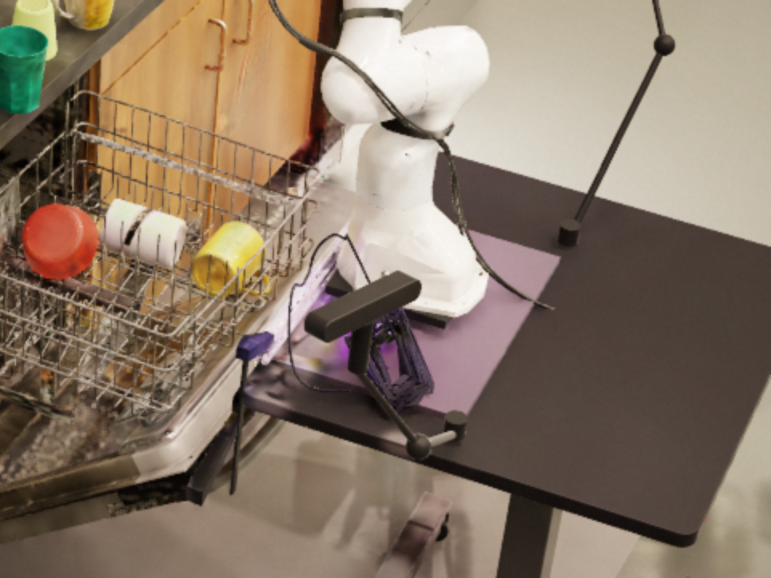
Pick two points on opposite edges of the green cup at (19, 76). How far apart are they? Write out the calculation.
Real size ~ 13.4 cm
Edge pixels: (19, 25), (19, 113)
Size in the image = 113 - 25 = 88 px
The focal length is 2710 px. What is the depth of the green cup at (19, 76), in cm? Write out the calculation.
Depth = focal length * real size / size in the image = 2710 * 13.4 / 88 = 412.7 cm
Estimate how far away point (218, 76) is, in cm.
490.2
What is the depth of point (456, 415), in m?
3.728
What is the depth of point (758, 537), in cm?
477.7
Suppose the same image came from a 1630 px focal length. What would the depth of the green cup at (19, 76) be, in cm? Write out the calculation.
Depth = focal length * real size / size in the image = 1630 * 13.4 / 88 = 248.2 cm
